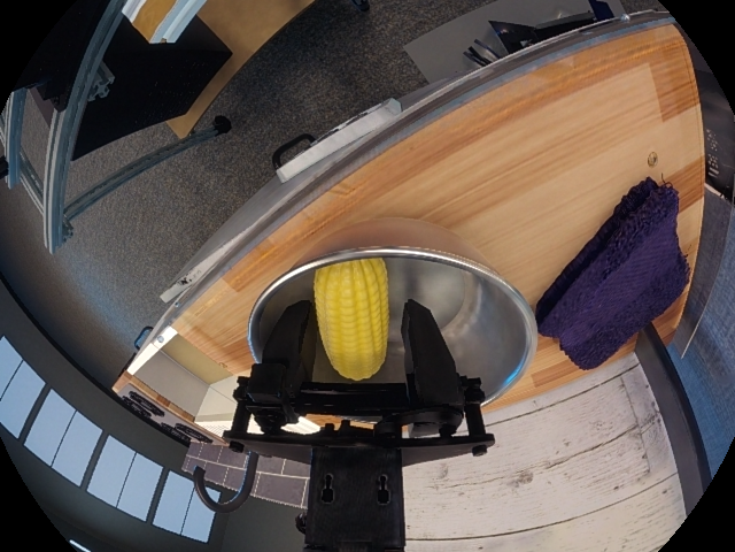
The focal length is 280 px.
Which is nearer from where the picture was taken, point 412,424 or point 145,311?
point 412,424

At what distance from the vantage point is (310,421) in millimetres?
273

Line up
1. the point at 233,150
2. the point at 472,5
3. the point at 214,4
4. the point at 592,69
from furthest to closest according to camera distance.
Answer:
1. the point at 233,150
2. the point at 472,5
3. the point at 214,4
4. the point at 592,69

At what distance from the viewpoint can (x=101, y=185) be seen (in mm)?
247

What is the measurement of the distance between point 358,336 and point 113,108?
38.9 cm

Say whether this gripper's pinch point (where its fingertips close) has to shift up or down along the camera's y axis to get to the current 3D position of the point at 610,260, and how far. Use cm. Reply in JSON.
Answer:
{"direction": "up", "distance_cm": 2.6}

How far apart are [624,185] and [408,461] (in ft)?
0.502

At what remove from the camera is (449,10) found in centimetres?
35.7

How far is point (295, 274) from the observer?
76 millimetres

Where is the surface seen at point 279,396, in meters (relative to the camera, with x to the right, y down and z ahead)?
(-0.028, 0.039, 0.081)

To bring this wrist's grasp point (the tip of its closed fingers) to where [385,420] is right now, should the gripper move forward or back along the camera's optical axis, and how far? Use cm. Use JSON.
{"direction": "back", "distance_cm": 5.0}

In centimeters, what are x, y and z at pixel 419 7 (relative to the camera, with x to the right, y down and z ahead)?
(10.5, -54.0, 36.1)

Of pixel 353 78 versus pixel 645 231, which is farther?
pixel 353 78

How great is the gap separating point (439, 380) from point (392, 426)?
2.2cm

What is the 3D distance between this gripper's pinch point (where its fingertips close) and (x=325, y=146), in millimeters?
134

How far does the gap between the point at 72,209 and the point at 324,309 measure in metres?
0.382

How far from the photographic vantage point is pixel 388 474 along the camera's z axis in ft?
0.216

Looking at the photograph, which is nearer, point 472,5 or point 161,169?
point 472,5

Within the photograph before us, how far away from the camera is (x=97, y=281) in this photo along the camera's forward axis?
1.037 metres

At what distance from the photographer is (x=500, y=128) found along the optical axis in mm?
84

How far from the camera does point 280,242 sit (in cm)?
12.7

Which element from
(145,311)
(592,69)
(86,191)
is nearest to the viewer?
(592,69)

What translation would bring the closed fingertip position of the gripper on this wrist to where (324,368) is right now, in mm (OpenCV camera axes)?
(-21, 33, 19)

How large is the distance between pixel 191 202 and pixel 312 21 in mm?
607

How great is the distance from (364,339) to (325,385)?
0.026 m

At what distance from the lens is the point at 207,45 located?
0.259m

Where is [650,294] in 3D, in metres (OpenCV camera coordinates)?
(0.168, 0.011, 0.102)
